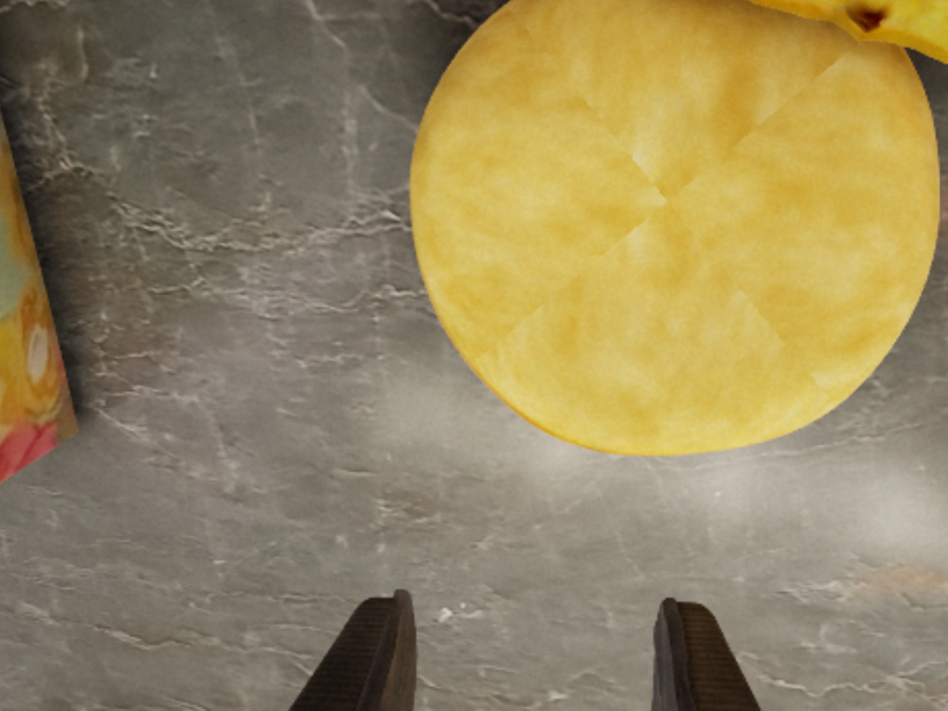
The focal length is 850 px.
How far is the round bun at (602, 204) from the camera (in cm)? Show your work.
Real size ≈ 9.1 cm
Edge pixels: (414, 151), (920, 295)
Size in the image = sqrt((920 - 414)^2 + (295 - 151)^2) = 526 px
Depth = focal length * real size / size in the image = 850 * 9.1 / 526 = 14.7 cm
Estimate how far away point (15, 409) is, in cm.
21.8
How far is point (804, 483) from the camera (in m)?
0.219
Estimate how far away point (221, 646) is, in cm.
28.1
